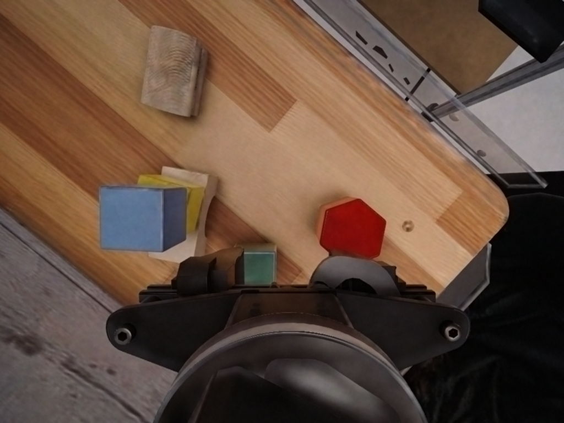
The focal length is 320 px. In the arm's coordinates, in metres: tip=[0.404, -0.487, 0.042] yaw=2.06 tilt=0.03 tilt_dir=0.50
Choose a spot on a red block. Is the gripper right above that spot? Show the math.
Red block: pixel (351, 218)
Going straight down, the gripper lands at: (284, 241)
Error right in the picture ≈ 0.040 m
Error up in the picture ≈ 0.020 m
Picture right, in the arm's axes = (cos(yaw), sin(yaw)) = (cos(2.06), sin(2.06)) = (-0.470, 0.883)
Picture up, in the arm's axes = (-sin(yaw), cos(yaw)) = (-0.883, -0.470)
Move = error right × picture right + error up × picture up = 0.040 × (-0.470, 0.883) + 0.020 × (-0.883, -0.470) = (-0.036, 0.026) m
New position = tip + move = (0.404, -0.487) + (-0.036, 0.026) = (0.368, -0.461) m
Length of the move = √((-0.036)² + 0.026²) = 0.044 m
Lined up (within 0.02 m)? 0.044 ≥ 0.02, so no
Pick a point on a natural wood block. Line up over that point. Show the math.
Natural wood block: pixel (182, 90)
Going straight down, the gripper lands at: (284, 241)
Error right in the picture ≈ -0.064 m
Error up in the picture ≈ 0.100 m
Picture right, in the arm's axes = (cos(yaw), sin(yaw)) = (cos(2.06), sin(2.06)) = (-0.470, 0.883)
Picture up, in the arm's axes = (-sin(yaw), cos(yaw)) = (-0.883, -0.470)
Move = error right × picture right + error up × picture up = -0.064 × (-0.470, 0.883) + 0.100 × (-0.883, -0.470) = (-0.058, -0.104) m
New position = tip + move = (0.404, -0.487) + (-0.058, -0.104) = (0.346, -0.591) m
Length of the move = √((-0.058)² + (-0.104)²) = 0.119 m
Lined up before the move (within 0.02 m)? 0.119 ≥ 0.02, so no
